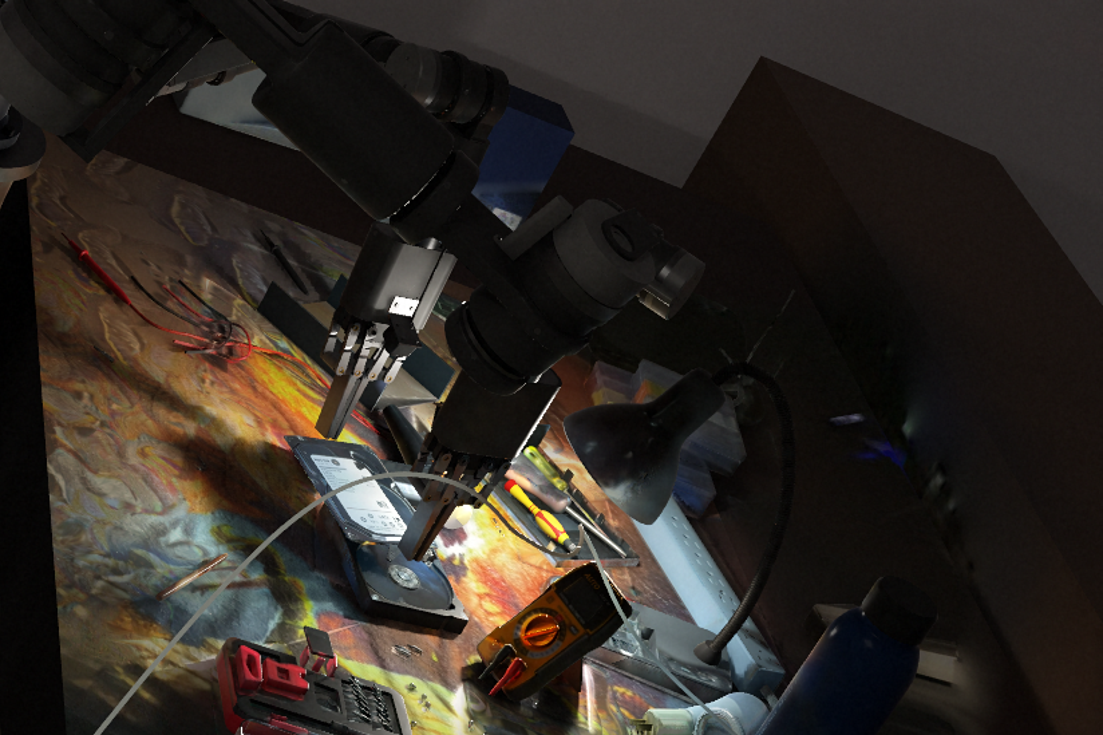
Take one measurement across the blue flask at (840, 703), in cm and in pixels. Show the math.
True size ~ 8.5 cm
Edge pixels: (796, 674), (879, 730)
Size in pixels = sqrt((879 - 796)**2 + (730 - 674)**2) = 100 px
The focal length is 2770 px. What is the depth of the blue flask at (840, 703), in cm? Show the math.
Distance = focal length * true size / size in pixels = 2770 * 8.5 / 100 = 235.4 cm
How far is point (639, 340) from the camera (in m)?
3.16
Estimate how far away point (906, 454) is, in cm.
334.1
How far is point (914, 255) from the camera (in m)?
3.62
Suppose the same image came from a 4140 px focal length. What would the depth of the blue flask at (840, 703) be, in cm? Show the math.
Distance = focal length * true size / size in pixels = 4140 * 8.5 / 100 = 351.9 cm
